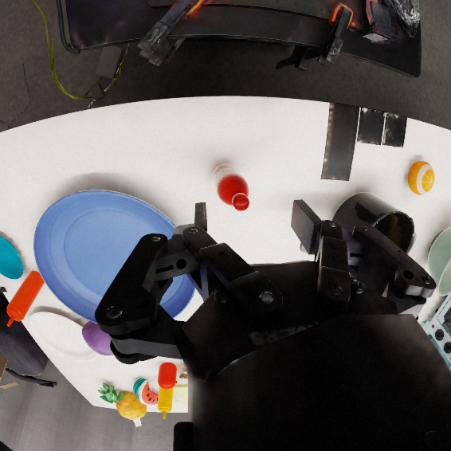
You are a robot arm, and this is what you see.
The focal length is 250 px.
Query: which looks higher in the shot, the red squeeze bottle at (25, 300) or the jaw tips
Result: The jaw tips
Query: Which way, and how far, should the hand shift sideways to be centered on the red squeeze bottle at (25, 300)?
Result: Left: 32.8 centimetres
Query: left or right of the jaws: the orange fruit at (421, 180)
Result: Right
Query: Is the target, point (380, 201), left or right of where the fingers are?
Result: Right
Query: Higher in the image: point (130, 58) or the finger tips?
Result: Point (130, 58)
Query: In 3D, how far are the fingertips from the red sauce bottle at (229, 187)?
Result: 6.6 centimetres
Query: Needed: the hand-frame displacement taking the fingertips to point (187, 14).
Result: Left: 5.1 centimetres, up: 19.0 centimetres, forward: 16.1 centimetres
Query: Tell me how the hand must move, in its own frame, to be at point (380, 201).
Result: Right: 20.6 centimetres, down: 3.5 centimetres, forward: 10.0 centimetres
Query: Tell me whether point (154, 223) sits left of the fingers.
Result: Yes
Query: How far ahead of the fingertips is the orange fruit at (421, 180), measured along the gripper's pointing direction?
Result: 11.8 centimetres
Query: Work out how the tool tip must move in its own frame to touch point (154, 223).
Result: Left: 10.0 centimetres, down: 8.1 centimetres, forward: 13.3 centimetres
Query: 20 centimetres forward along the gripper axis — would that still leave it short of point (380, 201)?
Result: No
